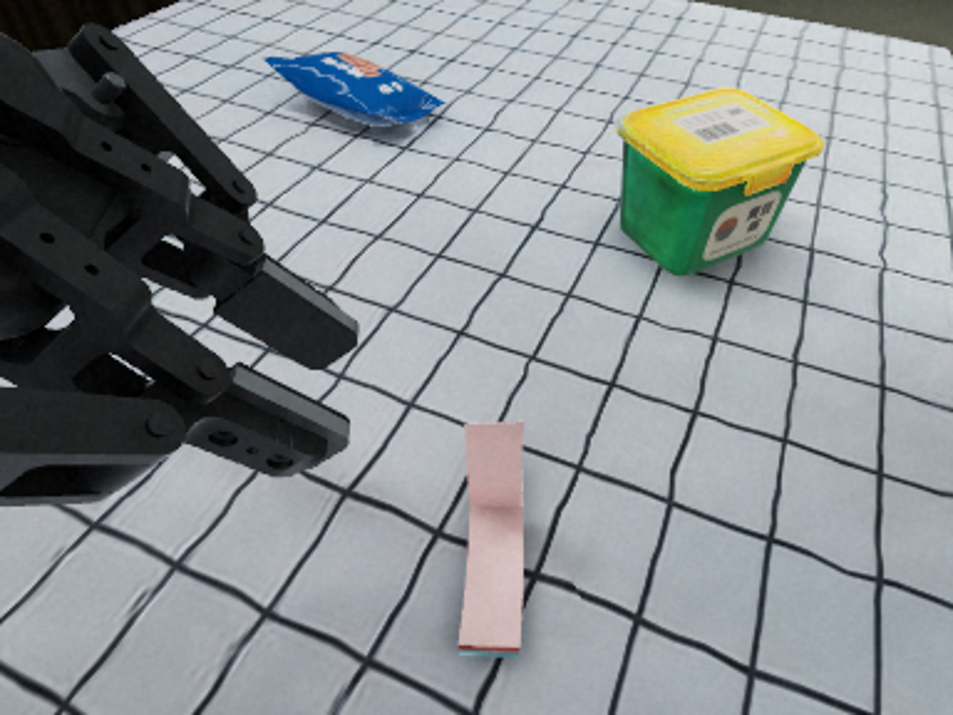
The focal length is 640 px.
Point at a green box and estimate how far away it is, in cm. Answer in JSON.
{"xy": [653, 199], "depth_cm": 32.5}
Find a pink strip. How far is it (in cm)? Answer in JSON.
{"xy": [485, 579], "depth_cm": 21.5}
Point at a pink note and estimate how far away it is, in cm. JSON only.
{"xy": [490, 470], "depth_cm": 22.2}
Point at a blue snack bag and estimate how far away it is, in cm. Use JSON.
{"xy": [318, 78], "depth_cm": 43.3}
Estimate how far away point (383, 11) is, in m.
0.608
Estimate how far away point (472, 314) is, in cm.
31.7
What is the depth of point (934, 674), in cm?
20.5
